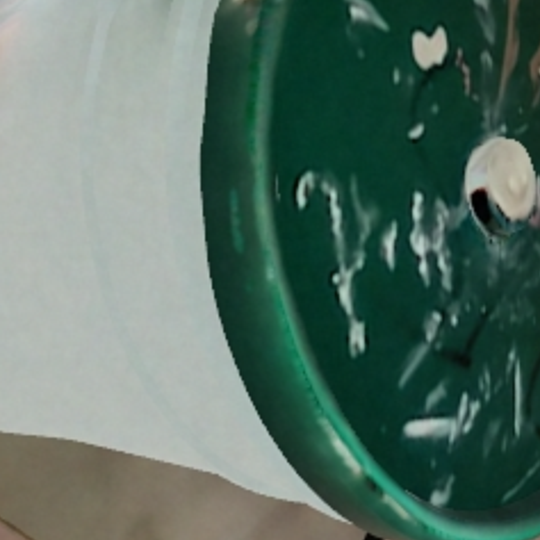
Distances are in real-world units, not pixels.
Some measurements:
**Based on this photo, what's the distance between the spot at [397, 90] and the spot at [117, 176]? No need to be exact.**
My estimate is 6cm.

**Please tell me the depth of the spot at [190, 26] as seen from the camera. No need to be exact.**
20cm or so.

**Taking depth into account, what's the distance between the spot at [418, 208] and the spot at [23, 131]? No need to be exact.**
Around 9cm, point to point.

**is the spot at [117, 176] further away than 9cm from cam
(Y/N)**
Y

